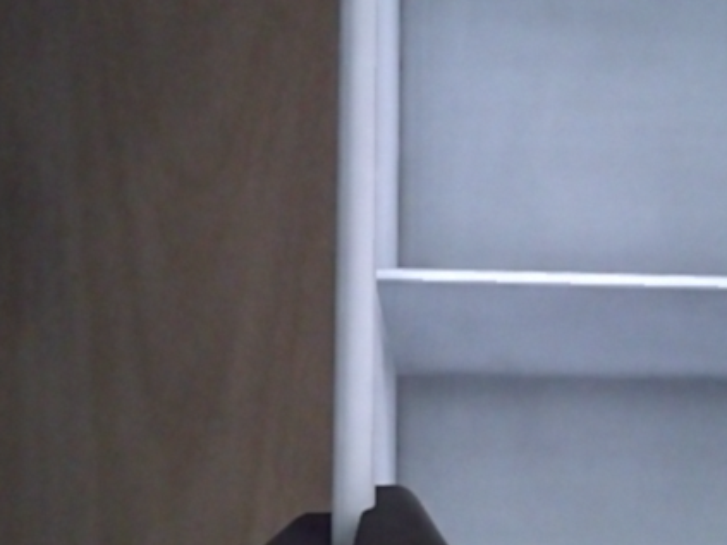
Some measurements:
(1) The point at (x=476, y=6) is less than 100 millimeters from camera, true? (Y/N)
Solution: N
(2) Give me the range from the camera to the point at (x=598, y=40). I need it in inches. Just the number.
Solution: 7.4
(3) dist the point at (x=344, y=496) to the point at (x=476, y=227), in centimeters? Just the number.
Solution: 8.5
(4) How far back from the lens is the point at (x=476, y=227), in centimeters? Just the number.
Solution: 18.2
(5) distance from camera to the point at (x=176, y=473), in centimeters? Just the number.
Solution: 23.8
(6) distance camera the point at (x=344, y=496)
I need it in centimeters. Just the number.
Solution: 10.1
